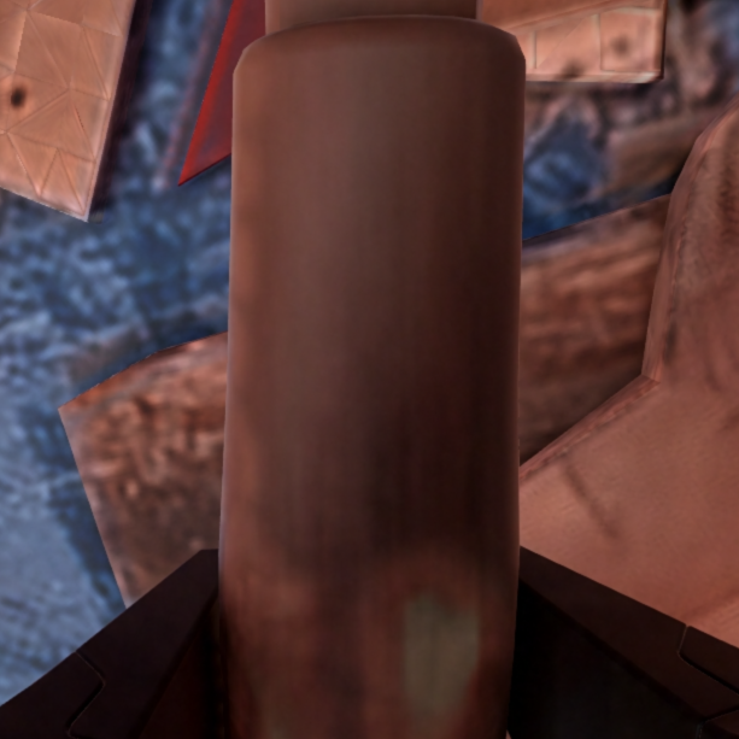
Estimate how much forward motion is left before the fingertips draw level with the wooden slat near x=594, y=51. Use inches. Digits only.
2.6
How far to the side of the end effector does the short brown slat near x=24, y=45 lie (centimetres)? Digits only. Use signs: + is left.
5.7
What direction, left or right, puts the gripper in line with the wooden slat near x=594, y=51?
right
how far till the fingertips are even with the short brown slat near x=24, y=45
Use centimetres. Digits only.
8.3
